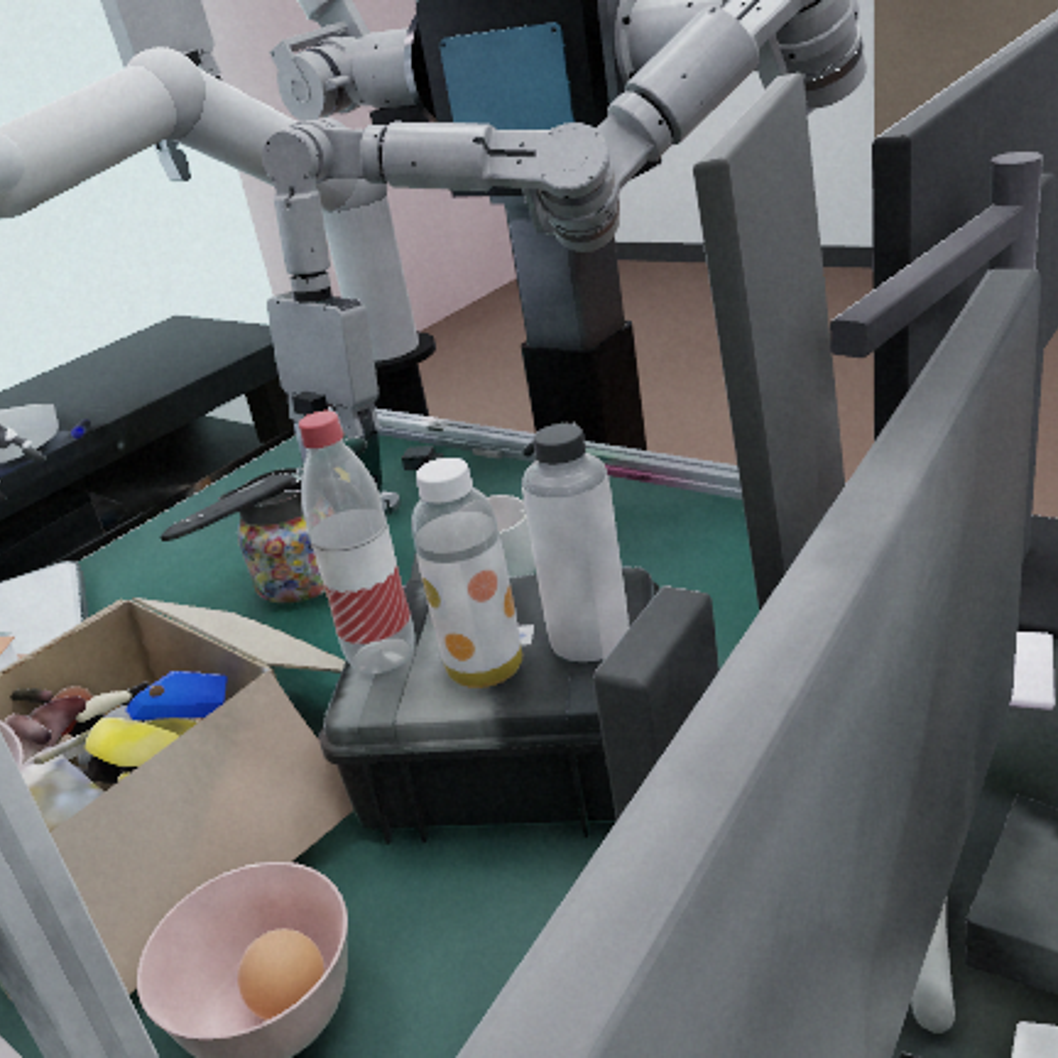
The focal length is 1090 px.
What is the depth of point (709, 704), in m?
0.344
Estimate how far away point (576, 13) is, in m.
1.425
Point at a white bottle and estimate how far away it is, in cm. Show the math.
Location: (584, 495)
Opposite edges: (536, 567), (619, 553)
Size in pixels = √((619 − 536)² + (567 − 553)²) = 84 px
Real size ≈ 6.4 cm
Depth = focal length × real size ÷ size in pixels = 1090 × 6.4 ÷ 84 = 83.0 cm
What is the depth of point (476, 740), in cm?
83.8
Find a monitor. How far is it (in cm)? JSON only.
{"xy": [755, 890], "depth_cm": 32.9}
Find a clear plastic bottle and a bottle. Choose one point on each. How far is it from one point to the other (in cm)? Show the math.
Clear plastic bottle: pixel (339, 510), depth ≈ 82.6 cm
Bottle: pixel (491, 635), depth ≈ 83.8 cm
Offset across the image ≈ 15.0 cm
Depth offset = 83.8 − 82.6 = 1.2 cm
Straight-line distance = √(offset across the image² + depth offset²) = √(15.0² + 1.2²) = 15.0 cm
